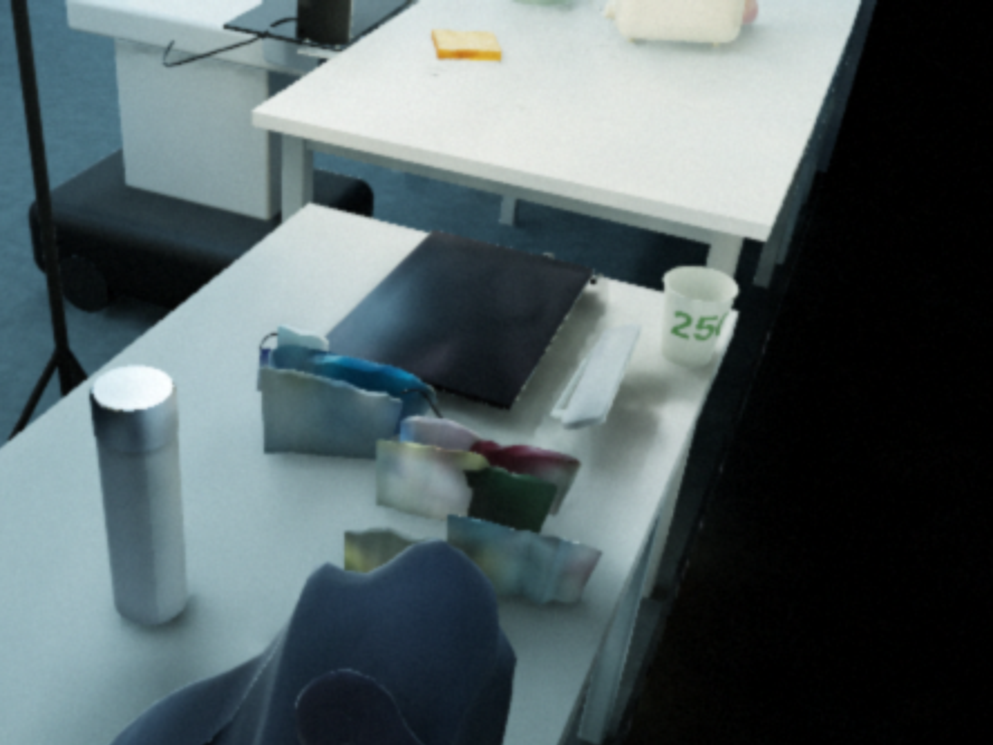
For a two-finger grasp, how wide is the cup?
0.07 meters.
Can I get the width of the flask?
0.06 meters.
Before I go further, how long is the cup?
0.11 meters.
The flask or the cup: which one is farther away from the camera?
The cup.
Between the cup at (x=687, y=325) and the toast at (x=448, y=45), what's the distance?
1.00 meters.
